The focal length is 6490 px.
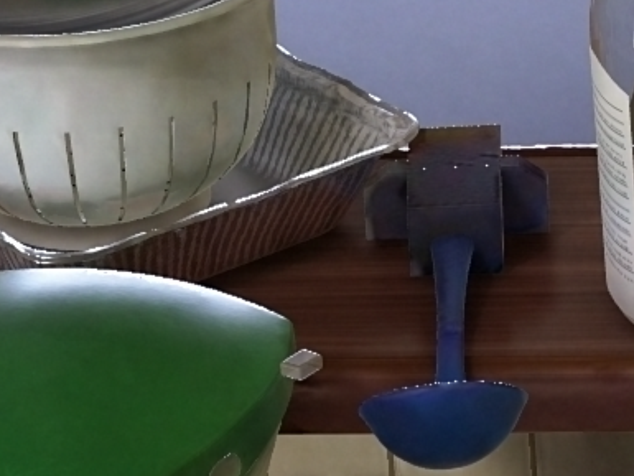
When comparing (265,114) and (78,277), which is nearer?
(78,277)

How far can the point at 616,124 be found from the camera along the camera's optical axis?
339.5 cm

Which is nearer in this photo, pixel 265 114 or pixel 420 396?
pixel 420 396

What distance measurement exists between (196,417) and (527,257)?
338 millimetres

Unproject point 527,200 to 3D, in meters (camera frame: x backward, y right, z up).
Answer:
(-3.546, 0.115, 0.021)

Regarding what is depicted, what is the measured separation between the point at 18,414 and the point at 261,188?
433 mm

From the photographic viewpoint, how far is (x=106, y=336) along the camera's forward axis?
331.7cm

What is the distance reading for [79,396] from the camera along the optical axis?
3264mm

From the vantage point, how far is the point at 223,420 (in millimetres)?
3267

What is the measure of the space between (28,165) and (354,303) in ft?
0.633

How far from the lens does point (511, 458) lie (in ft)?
11.988

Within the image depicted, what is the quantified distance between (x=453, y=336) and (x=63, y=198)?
244mm

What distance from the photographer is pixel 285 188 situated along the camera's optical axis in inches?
138.17

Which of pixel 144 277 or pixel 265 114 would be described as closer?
pixel 144 277

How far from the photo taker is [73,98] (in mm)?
3500

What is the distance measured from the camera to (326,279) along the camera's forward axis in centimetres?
353.6

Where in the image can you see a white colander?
(109, 158)

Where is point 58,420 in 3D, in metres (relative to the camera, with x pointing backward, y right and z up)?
(-3.245, -0.129, -0.091)
